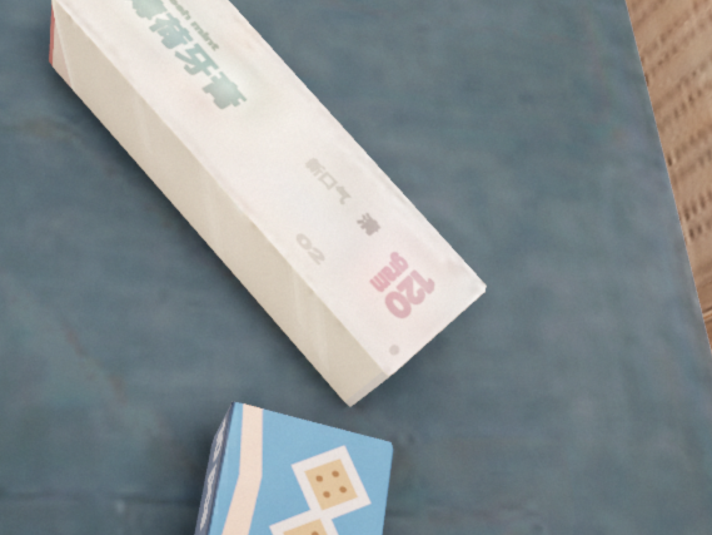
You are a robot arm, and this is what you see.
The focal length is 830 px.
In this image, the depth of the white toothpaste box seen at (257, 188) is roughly 30.1 cm.
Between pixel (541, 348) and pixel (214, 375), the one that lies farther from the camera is pixel (541, 348).
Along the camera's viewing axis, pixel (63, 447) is 27.6 cm out.
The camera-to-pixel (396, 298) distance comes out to 30.2 cm.
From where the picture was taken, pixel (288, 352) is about 32.2 cm away.
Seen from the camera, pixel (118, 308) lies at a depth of 30.5 cm.
